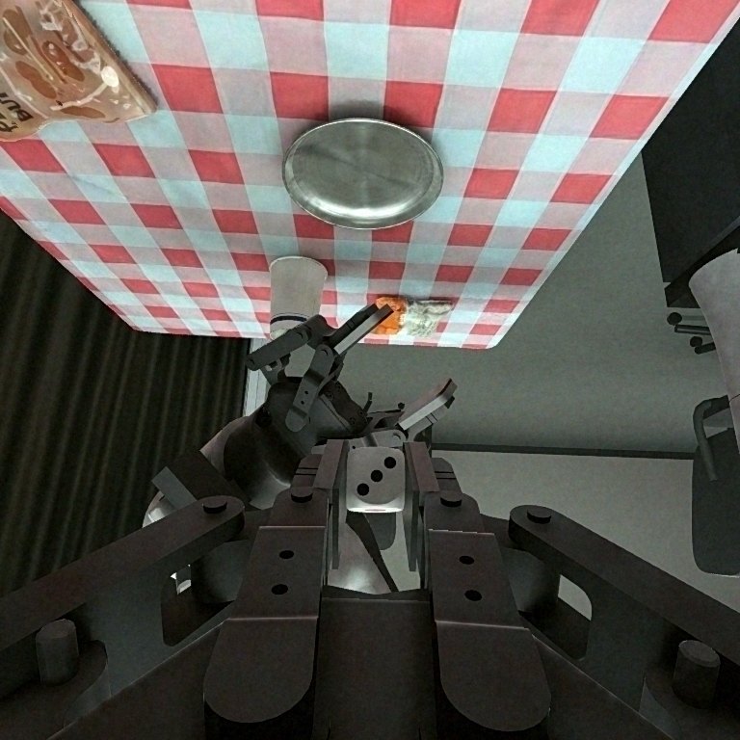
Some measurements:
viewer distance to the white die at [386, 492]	6 in
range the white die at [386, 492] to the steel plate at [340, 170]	14 in
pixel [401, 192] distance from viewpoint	18 in
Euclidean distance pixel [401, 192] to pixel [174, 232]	10 in
